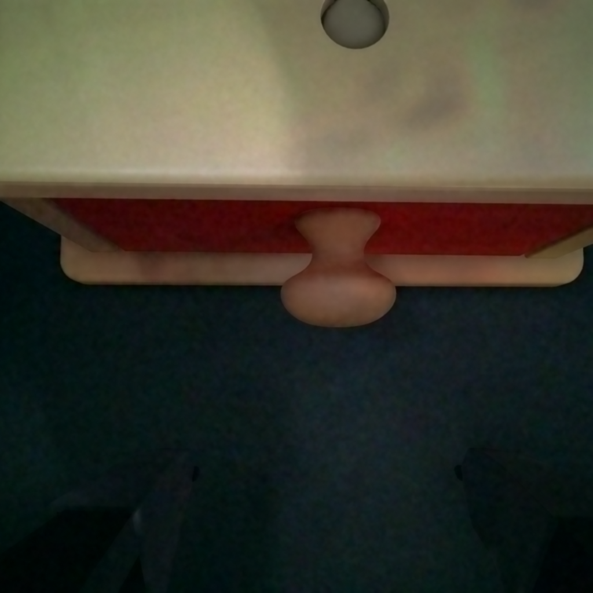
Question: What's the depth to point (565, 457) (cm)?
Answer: 18.4cm

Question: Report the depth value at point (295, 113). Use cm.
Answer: 8.0cm

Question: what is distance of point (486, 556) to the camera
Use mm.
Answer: 181mm

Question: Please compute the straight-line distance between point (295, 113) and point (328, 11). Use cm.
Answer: 1.6cm

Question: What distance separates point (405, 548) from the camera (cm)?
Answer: 18.0cm

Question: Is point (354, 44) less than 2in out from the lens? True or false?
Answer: false

